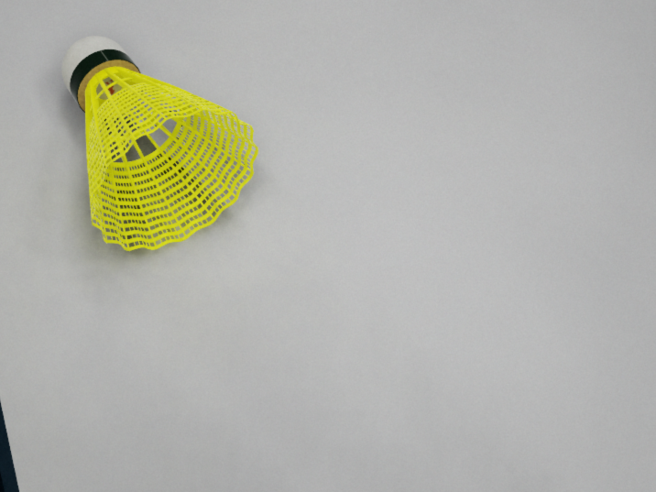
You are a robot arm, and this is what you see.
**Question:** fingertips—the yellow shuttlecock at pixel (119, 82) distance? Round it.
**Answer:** The straight-line distance between the gripper tips and the yellow shuttlecock at pixel (119, 82) is 0.21 metres.

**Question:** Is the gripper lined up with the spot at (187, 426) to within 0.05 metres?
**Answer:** no

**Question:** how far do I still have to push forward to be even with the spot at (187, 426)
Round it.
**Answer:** Moving straight along its axis, the tool tip reaches the level of the spot at (187, 426) after 0.14 metres.

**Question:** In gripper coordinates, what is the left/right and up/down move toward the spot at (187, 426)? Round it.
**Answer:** To line the gripper up with the spot at (187, 426) in its own frame, it should move 0.05 metres left and 0.09 metres down.

